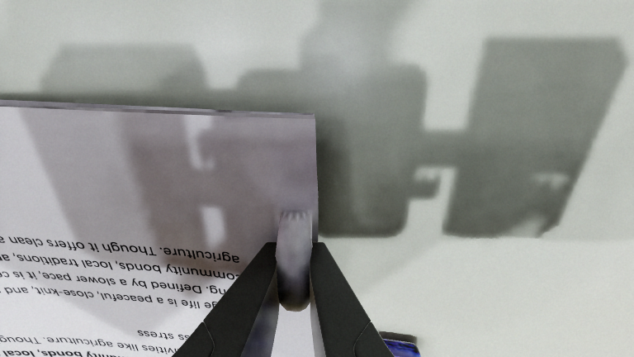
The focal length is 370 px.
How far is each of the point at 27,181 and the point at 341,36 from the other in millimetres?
103

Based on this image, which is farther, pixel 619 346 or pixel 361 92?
pixel 619 346

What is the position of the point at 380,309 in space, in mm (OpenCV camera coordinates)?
(27, 55, 153)

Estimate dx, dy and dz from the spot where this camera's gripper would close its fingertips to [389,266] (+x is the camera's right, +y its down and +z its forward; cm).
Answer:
(3.5, 1.1, 3.0)

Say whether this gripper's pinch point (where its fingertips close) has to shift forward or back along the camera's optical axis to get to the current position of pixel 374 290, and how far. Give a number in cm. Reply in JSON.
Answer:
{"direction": "forward", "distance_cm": 3.7}

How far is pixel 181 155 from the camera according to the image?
101 mm

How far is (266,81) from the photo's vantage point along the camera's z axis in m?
0.103

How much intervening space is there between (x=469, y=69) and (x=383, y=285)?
87mm

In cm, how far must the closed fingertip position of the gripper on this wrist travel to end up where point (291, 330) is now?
4.1

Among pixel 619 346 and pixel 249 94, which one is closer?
pixel 249 94

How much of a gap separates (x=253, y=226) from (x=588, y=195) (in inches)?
4.40

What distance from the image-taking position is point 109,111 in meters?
0.096

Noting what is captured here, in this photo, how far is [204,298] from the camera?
0.132 metres

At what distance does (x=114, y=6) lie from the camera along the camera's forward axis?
93 mm

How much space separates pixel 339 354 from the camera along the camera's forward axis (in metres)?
0.068

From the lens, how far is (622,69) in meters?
0.101

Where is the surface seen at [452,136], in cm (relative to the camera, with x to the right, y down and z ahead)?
(4.2, -1.3, 11.2)

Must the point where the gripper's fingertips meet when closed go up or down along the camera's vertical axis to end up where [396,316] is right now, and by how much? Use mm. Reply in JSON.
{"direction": "down", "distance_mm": 36}

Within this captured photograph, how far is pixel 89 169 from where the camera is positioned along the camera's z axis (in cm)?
10.7

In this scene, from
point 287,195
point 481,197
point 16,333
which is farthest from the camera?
point 16,333

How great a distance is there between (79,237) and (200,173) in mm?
54

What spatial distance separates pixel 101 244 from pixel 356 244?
88mm

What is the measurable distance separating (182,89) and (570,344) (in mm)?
193

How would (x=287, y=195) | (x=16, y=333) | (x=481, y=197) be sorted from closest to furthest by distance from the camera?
1. (x=287, y=195)
2. (x=481, y=197)
3. (x=16, y=333)

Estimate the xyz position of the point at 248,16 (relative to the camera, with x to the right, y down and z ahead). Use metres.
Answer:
(-0.018, -0.042, 0.095)

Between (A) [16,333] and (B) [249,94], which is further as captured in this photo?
(A) [16,333]

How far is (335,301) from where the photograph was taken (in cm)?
8.2
